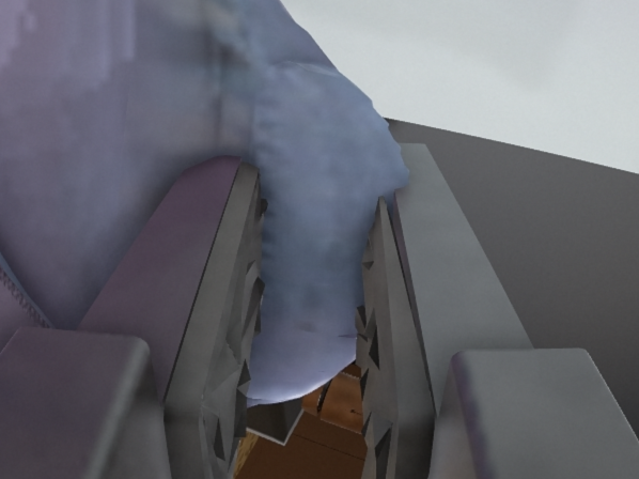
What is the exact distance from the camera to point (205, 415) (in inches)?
1.33

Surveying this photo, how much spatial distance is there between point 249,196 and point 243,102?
0.42 inches

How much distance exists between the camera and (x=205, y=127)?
0.06 m

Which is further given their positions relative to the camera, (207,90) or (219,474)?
(207,90)

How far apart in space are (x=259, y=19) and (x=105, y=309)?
34mm

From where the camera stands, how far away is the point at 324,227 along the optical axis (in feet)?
0.19

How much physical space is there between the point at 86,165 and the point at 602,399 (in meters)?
0.04

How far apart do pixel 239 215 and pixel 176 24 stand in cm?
1.9

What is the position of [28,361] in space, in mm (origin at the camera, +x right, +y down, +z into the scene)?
(-14, 6, 27)

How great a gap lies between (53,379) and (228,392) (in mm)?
15

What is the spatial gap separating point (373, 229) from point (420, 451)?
0.083ft

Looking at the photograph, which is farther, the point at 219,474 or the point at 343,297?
the point at 343,297

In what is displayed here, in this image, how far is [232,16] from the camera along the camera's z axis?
0.06 metres

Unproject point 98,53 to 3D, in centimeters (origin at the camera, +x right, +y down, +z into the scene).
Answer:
(-1.8, -1.5, 4.8)

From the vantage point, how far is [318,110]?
0.06 metres

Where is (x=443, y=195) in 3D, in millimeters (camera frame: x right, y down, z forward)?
(11, -4, 55)

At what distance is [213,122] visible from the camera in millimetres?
60

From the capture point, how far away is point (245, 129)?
0.06m

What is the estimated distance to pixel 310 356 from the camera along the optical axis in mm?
62

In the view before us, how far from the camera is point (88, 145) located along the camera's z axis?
5.0cm
